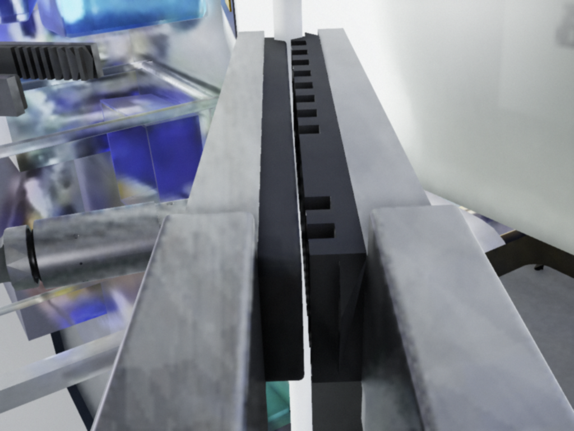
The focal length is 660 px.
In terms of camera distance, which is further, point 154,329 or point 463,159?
point 463,159

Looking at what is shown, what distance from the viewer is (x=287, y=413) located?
3.379 feet

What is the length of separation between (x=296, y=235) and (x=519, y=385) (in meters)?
0.022

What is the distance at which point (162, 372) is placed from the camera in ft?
0.099

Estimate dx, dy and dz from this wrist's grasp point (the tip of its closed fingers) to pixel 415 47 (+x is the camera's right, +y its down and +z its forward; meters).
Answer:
(0.025, -0.013, 0.037)

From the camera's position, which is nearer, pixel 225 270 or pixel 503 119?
pixel 225 270

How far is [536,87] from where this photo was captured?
0.109 meters

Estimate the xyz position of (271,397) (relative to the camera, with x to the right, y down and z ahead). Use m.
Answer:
(-0.025, 0.290, 1.058)

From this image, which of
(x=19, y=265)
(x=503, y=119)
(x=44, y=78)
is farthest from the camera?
(x=19, y=265)

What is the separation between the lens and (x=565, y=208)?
11.0 cm

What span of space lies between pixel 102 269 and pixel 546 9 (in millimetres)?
556

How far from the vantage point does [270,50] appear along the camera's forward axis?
0.085 metres

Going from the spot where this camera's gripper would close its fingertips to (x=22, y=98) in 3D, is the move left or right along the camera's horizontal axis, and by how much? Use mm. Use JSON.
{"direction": "left", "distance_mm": 87}

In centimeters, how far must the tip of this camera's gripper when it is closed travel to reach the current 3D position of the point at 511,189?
5.0

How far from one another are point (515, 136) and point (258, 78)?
0.059 m

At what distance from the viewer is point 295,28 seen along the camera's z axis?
8.8cm

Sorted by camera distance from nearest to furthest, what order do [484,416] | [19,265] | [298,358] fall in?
[484,416] → [298,358] → [19,265]

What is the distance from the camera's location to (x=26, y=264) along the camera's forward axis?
0.592m

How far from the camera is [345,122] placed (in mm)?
64

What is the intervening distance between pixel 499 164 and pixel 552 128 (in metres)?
0.014

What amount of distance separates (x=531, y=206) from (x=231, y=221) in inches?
3.48

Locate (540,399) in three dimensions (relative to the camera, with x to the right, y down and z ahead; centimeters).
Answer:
(1.1, 0.8, 2.8)

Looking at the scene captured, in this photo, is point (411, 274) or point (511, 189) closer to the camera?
point (411, 274)

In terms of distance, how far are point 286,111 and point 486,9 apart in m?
0.062

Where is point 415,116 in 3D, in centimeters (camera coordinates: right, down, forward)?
(2.7, -2.0, 13.6)

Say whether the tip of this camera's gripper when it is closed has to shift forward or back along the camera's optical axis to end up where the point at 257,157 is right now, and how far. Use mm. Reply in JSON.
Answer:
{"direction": "back", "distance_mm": 36}

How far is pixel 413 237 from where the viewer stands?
0.129 feet
